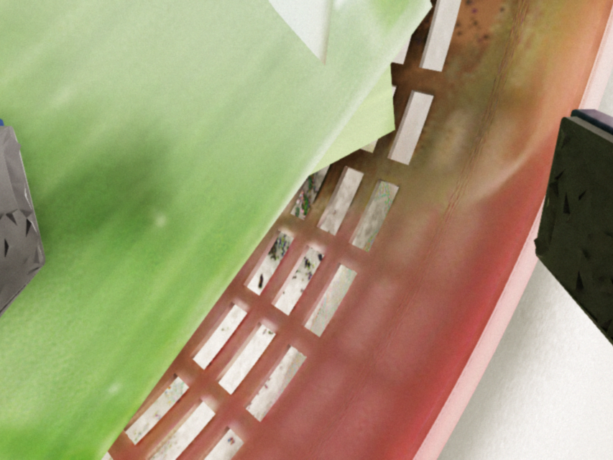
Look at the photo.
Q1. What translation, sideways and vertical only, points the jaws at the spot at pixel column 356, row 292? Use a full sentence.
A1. For the TCP to aim directly at the spot at pixel column 356, row 292, the required in-plane correction is 22 mm right and 62 mm down.

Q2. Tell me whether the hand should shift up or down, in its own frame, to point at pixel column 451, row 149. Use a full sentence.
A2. In the tool frame, the vertical direction toward pixel column 451, row 149 is down.

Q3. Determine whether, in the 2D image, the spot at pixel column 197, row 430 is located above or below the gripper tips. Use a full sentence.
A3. The spot at pixel column 197, row 430 appears below the gripper tips in the 2D image.

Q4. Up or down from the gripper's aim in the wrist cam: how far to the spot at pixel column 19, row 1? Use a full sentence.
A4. To line the gripper up with the spot at pixel column 19, row 1 in its own frame, it must move 29 mm up.

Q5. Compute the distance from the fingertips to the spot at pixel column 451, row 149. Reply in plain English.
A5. Distance from the fingertips to the spot at pixel column 451, row 149: 101 mm.

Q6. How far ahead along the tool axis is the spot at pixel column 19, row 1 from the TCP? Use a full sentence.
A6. Depth-wise, along the approach, the spot at pixel column 19, row 1 lies in front of the fingers by 21 mm.

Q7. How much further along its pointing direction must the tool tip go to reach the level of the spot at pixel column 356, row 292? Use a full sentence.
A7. In the gripper's forward direction, the gap from the tips to the spot at pixel column 356, row 292 measures 66 mm.

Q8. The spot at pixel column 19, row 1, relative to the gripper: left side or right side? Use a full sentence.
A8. To reach the spot at pixel column 19, row 1, the hand has to go left.

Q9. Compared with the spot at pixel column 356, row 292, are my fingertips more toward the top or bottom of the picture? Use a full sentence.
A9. The fingertips are closer to the top edge than the spot at pixel column 356, row 292.

